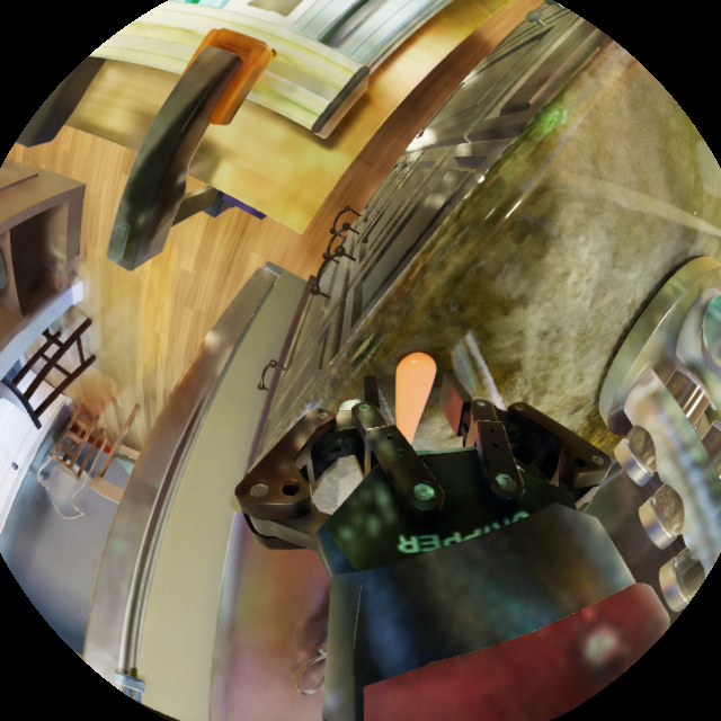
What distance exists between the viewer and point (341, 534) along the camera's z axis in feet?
0.211

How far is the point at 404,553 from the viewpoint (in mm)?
57

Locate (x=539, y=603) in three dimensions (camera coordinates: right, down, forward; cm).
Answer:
(2.5, 3.4, 2.3)

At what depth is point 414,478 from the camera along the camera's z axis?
76 millimetres

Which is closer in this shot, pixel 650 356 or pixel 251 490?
pixel 251 490

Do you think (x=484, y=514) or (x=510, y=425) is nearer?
(x=484, y=514)

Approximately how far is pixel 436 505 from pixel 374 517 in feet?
0.057

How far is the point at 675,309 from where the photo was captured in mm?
98

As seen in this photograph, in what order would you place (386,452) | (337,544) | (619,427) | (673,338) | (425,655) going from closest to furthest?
1. (425,655)
2. (337,544)
3. (386,452)
4. (673,338)
5. (619,427)

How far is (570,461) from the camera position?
0.079 metres

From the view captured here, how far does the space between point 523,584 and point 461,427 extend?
11.3 cm

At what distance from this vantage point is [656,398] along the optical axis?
0.119 meters

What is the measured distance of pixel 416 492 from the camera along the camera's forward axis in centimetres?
7.0

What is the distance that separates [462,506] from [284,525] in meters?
0.053

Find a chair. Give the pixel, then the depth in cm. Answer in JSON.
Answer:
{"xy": [115, 495], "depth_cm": 109.3}

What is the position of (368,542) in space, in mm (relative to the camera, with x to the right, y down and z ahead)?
(2, 46, 61)

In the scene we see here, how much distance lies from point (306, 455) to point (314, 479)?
0.061ft

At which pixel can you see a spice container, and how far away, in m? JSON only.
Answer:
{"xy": [641, 509], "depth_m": 0.112}

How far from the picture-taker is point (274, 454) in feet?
0.300
